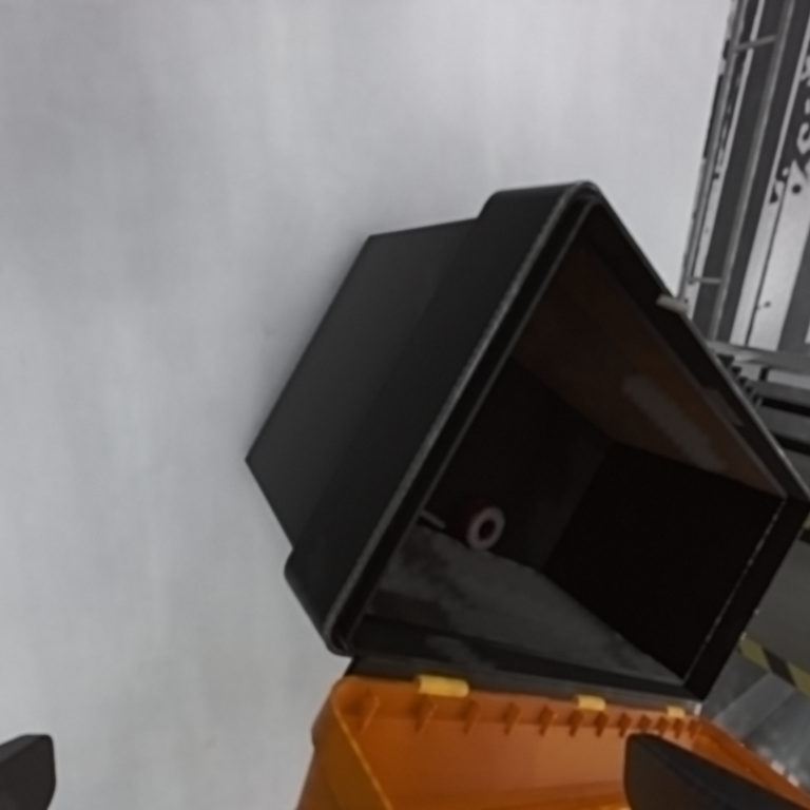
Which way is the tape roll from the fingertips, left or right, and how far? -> Looks like 0.098 m right.
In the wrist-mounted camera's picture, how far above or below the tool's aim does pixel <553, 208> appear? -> That's 0.106 m up, gripper frame.
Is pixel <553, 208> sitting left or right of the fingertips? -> Confirmed: right.
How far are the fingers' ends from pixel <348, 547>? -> About 0.088 m straight-line.
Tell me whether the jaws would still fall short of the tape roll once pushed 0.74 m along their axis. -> no
